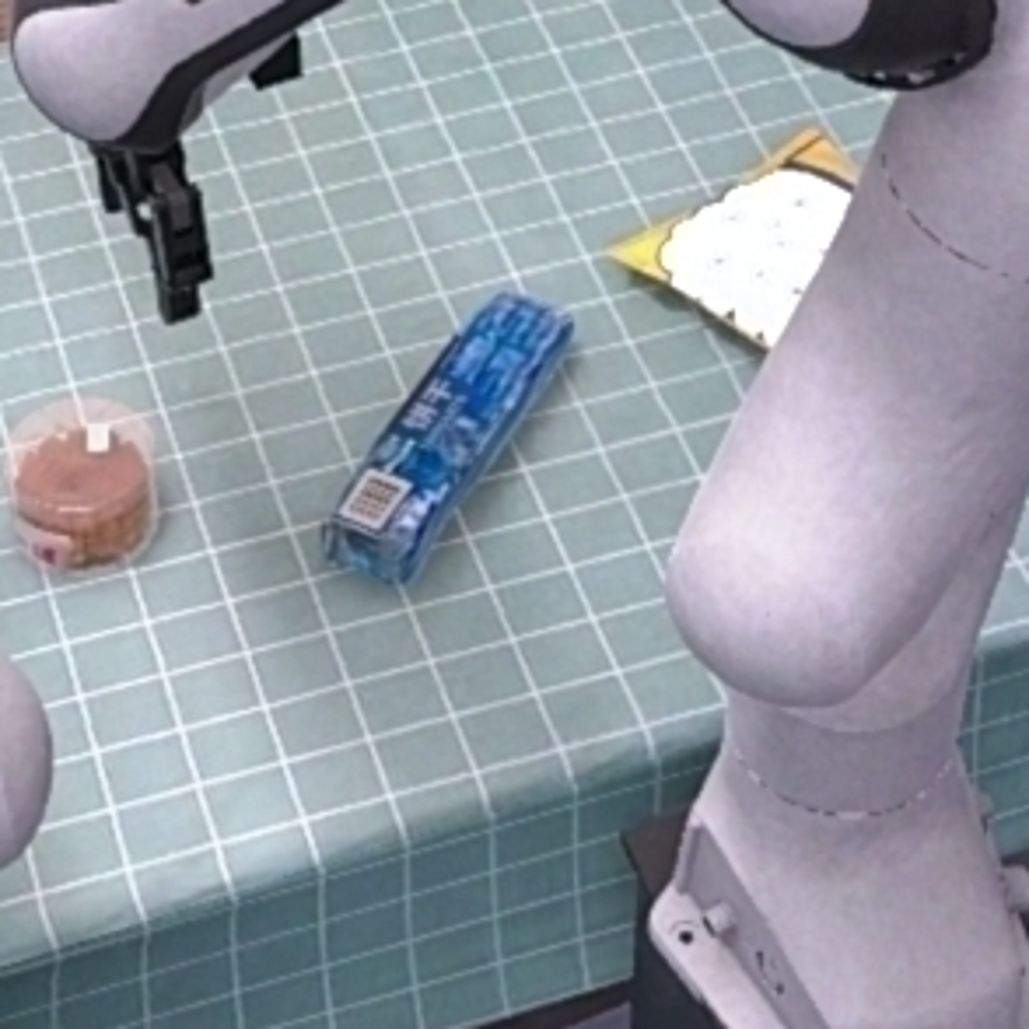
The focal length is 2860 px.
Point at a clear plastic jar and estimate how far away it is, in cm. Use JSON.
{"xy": [131, 526], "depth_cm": 162.8}
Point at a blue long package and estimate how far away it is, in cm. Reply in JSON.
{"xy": [502, 379], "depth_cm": 167.1}
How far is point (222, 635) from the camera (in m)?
1.603
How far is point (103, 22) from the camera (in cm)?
120.1
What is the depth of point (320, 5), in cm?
113.8
